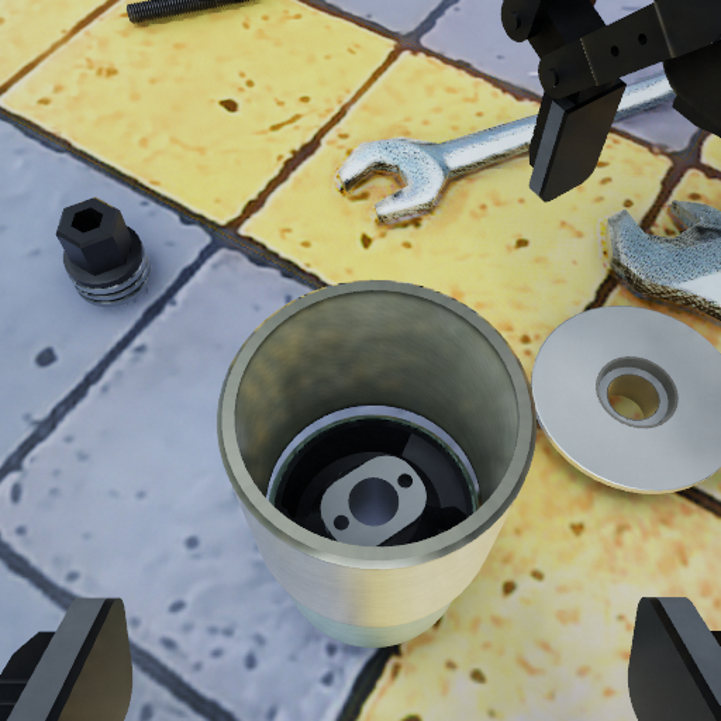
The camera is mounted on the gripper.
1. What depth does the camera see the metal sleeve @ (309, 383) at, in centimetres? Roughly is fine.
21
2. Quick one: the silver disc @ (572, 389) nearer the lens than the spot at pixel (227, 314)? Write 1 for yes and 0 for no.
1
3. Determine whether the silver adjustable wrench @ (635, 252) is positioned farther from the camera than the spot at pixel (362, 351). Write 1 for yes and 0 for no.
1
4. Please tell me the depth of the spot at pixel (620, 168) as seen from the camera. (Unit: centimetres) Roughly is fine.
36
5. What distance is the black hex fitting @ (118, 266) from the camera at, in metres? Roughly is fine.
0.31
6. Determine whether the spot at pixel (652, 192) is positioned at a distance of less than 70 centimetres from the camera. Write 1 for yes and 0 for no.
1
